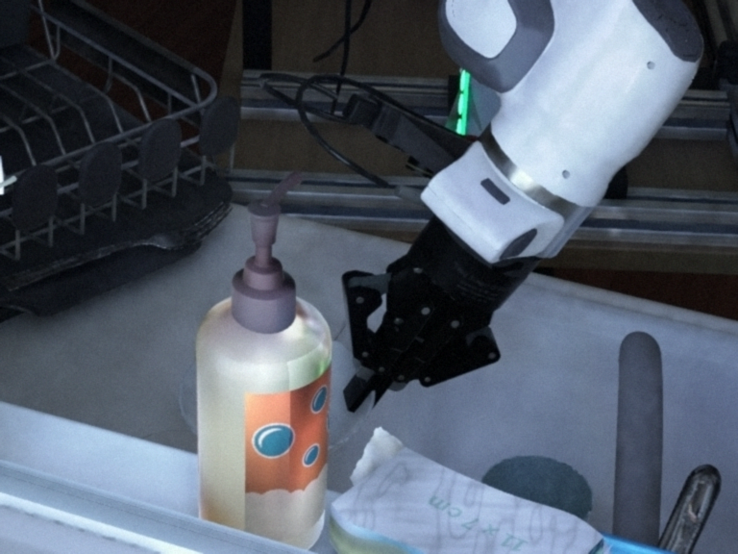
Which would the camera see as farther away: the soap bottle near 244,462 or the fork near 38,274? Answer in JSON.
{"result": "fork"}
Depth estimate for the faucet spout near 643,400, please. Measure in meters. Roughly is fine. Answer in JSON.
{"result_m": 1.1}
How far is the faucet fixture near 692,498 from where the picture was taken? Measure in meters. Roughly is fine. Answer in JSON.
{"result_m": 1.0}
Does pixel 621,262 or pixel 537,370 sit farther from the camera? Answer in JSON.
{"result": "pixel 621,262"}
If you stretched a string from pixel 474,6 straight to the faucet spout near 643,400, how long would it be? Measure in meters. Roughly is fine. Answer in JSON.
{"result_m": 0.3}
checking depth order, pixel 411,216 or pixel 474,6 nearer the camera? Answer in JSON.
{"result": "pixel 474,6"}
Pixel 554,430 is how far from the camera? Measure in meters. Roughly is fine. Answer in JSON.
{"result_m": 1.5}
